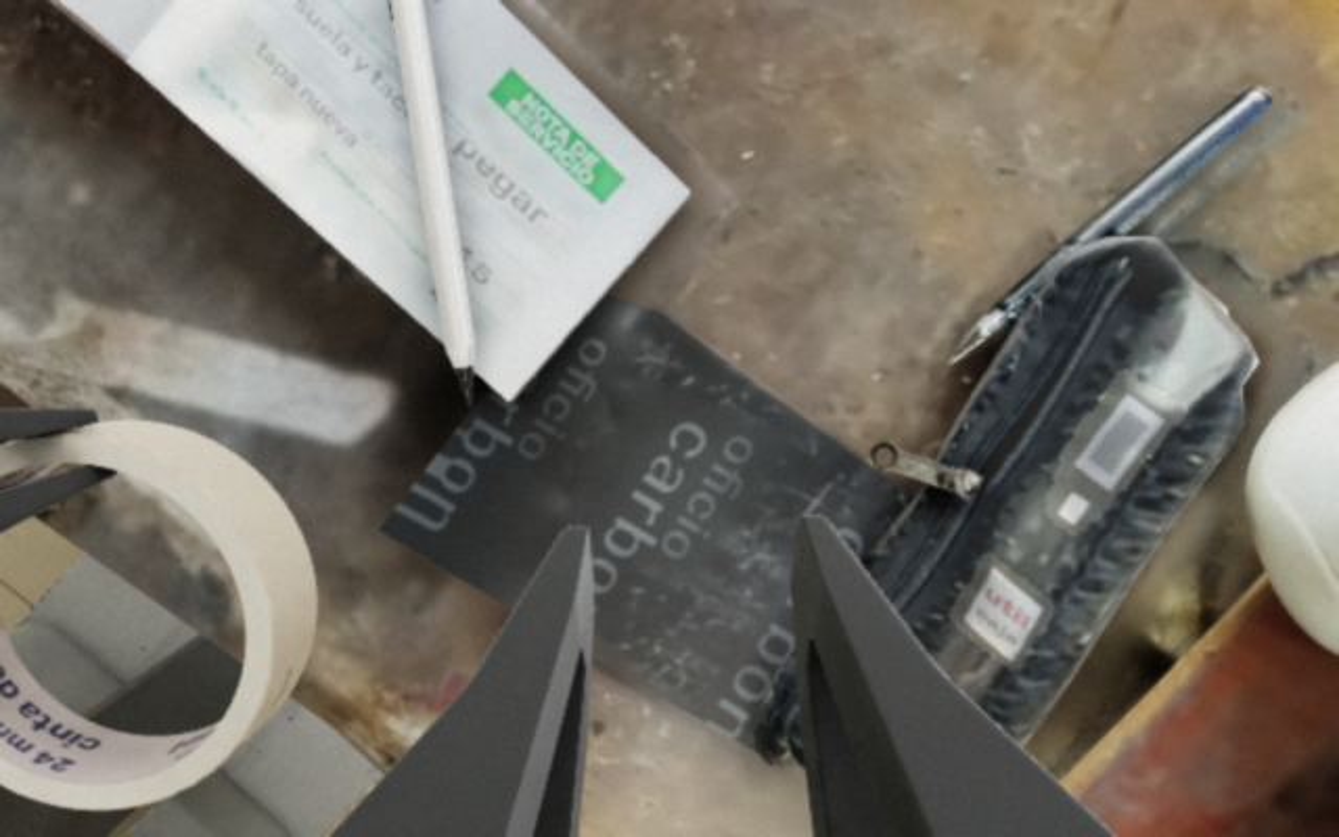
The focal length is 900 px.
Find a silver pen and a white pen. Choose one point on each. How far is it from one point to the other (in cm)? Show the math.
Silver pen: pixel (1149, 189), depth: about 29.0 cm
White pen: pixel (459, 344), depth: about 28.1 cm
Difference across the image: about 22.6 cm
Depth difference = 29.0 - 28.1 = 0.9 cm
Total distance = sqrt(difference across the image^2 + depth difference^2) = sqrt(22.6^2 + 0.9^2) = 22.6 cm
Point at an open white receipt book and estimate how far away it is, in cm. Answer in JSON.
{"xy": [540, 143], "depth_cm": 28.4}
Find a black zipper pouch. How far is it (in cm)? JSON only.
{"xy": [1105, 492], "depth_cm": 27.6}
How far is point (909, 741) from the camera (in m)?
0.072
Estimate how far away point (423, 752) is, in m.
0.075
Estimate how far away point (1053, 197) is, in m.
0.301
